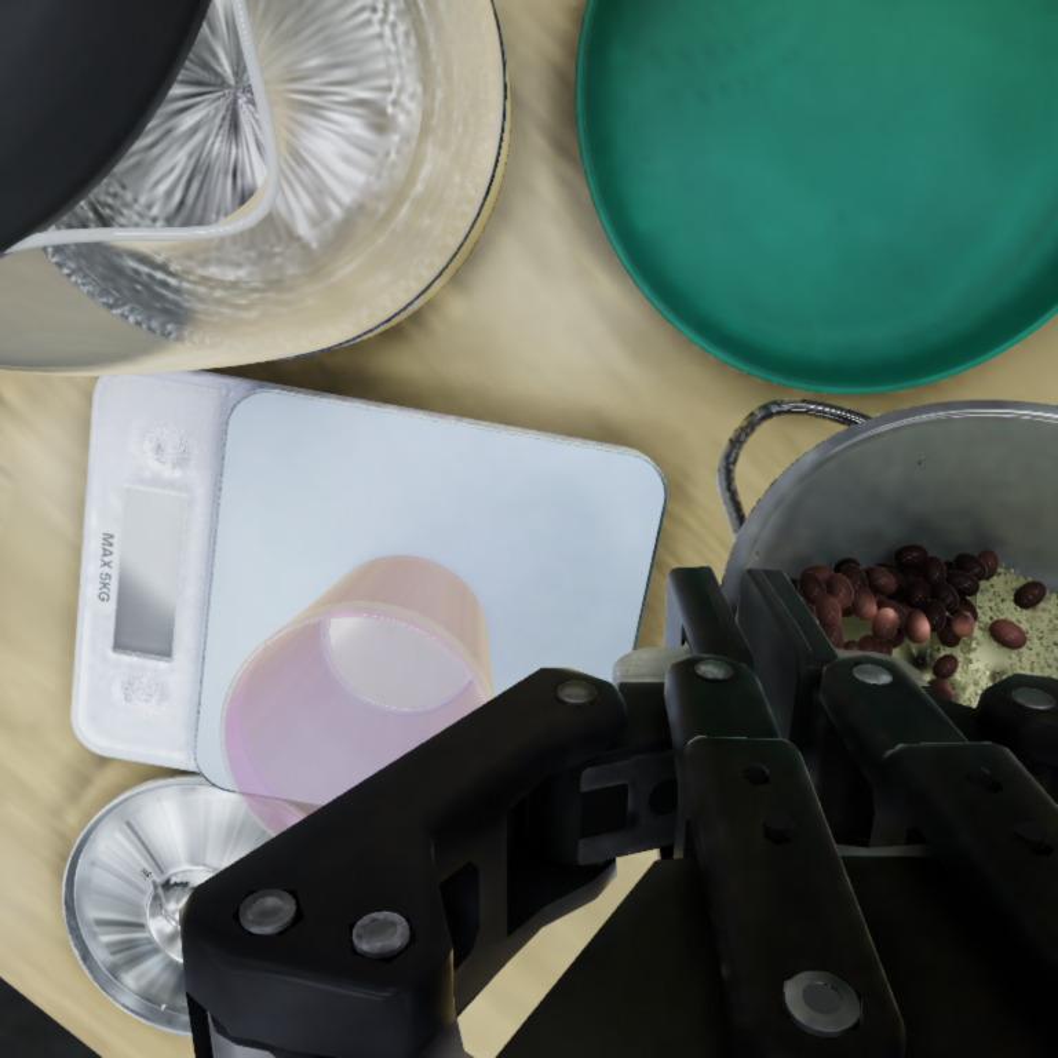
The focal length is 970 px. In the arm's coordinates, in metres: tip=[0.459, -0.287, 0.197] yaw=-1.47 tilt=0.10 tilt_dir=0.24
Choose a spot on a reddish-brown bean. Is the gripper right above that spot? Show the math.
Reddish-brown bean: at (915, 573)
Spot straight below the gripper: (640, 464)
Error right in the picture: about 0.052 m
Error up in the picture: about -0.005 m
Picture right, in the arm's axes = (cos(yaw), sin(yaw)) = (cos(-1.47), sin(-1.47)) = (0.101, -0.995)
Picture up, in the arm's axes = (-sin(yaw), cos(yaw)) = (0.995, 0.101)
Move = error right * picture right + error up * picture up = 0.052 * (0.101, -0.995) + (-0.005) * (0.995, 0.101) = (0.000, -0.052) m
Goal = tip + move = (0.459, -0.287) + (0.000, -0.052) = (0.459, -0.339) m
Length of the move = sqrt(0.000^2 + (-0.052)^2) = 0.052 m
Lined up (within 0.02 m)? 0.052 >= 0.02, so no
